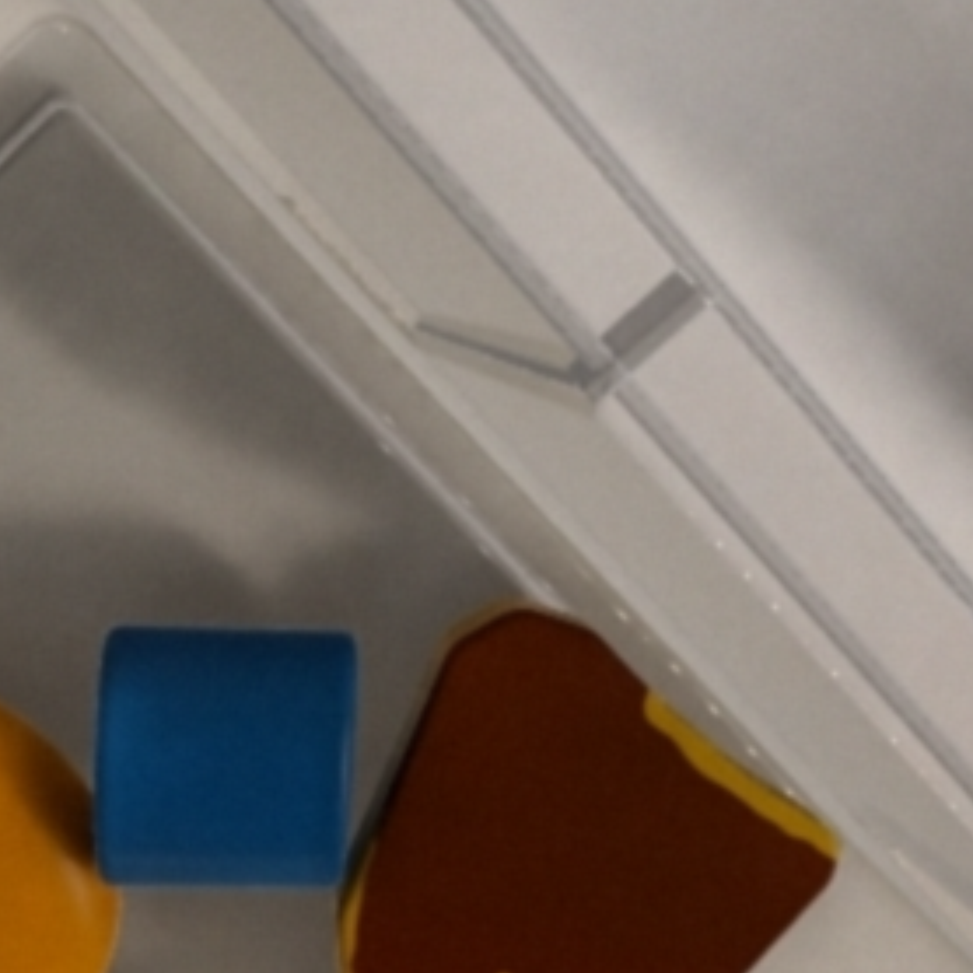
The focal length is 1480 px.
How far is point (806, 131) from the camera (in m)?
0.184
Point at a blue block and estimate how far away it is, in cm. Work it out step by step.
Pixel: (194, 740)
Edge pixels: (225, 626), (225, 889)
Size in the image = 889 - 626 = 263 px
Physical size ≈ 3.4 cm
Depth = focal length · physical size / size in the image = 1480 · 3.4 / 263 = 19.1 cm
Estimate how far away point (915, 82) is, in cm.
18.3
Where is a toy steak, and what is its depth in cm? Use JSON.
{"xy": [572, 887], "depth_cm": 19.5}
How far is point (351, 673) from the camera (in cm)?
17.9
